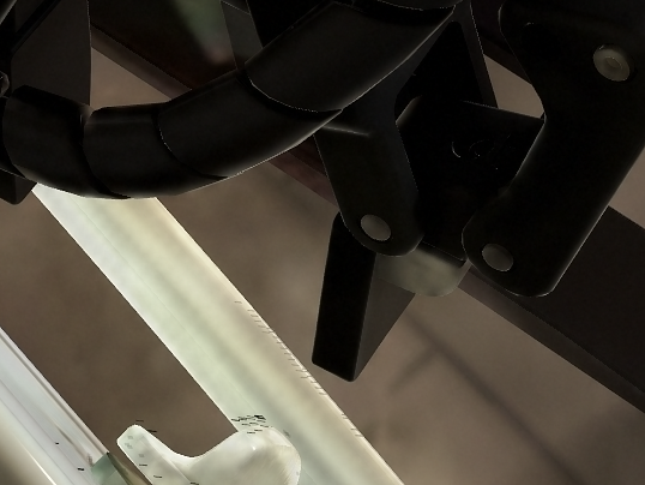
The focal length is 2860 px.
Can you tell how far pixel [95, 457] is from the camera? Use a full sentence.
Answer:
The distance between the camera and pixel [95, 457] comes out to 0.608 m.
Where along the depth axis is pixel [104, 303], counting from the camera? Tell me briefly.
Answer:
Looking through the camera, pixel [104, 303] is about 1.530 m away.
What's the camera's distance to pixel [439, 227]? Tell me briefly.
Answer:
Along the camera's viewing axis, pixel [439, 227] is 0.386 m out.
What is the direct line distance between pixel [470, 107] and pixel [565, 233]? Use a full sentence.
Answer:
Measured point to point, pixel [470, 107] and pixel [565, 233] are 0.032 m apart.
